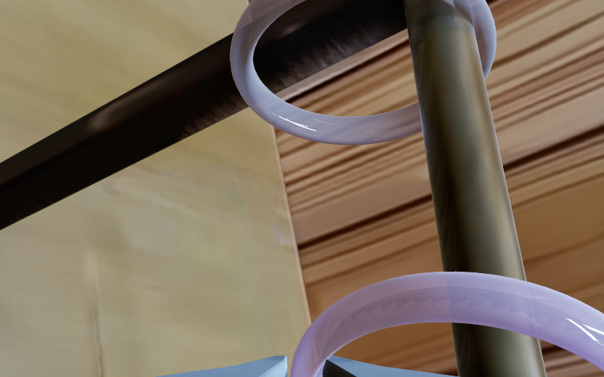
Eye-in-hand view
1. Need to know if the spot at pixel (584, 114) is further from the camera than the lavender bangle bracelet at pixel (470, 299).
Yes.
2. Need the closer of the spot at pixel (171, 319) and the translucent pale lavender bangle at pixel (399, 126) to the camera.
The translucent pale lavender bangle at pixel (399, 126).
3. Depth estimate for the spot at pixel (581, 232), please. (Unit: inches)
19.5 in.
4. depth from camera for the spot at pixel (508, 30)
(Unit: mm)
556 mm.
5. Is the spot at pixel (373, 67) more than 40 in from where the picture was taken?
No.
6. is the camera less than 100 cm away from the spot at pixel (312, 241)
Yes.
